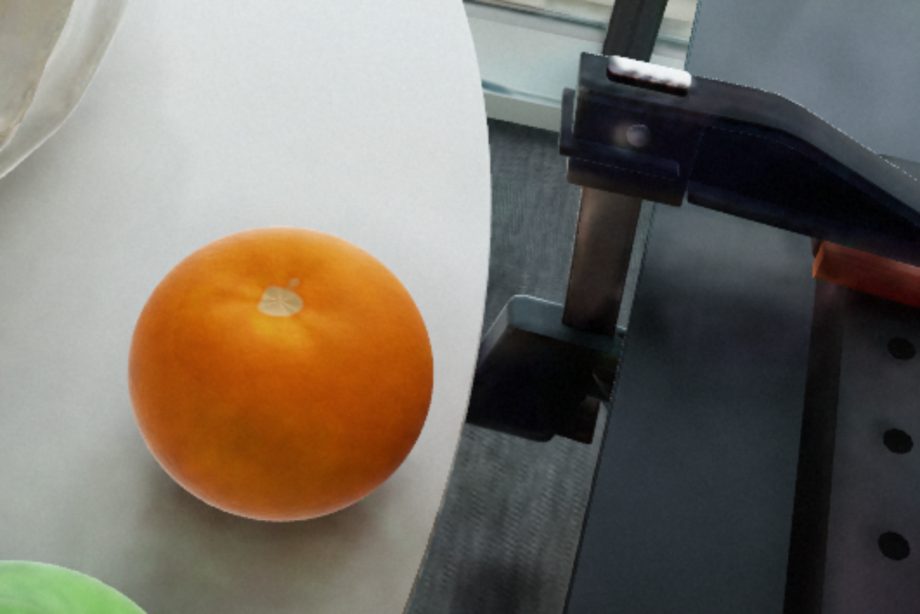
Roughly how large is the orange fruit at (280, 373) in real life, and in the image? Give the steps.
True size ≈ 7.2 cm
Edge pixels: (126, 373), (432, 373)
Size in the image = 432 - 126 = 306 px
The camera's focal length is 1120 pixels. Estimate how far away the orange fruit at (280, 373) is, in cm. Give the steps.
Depth = focal length · true size / size in the image = 1120 · 7.2 / 306 = 26.4 cm
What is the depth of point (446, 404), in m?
0.316
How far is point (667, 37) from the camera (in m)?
1.571
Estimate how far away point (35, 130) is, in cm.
31.8
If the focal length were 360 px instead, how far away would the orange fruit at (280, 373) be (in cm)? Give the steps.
Depth = focal length · true size / size in the image = 360 · 7.2 / 306 = 8.5 cm
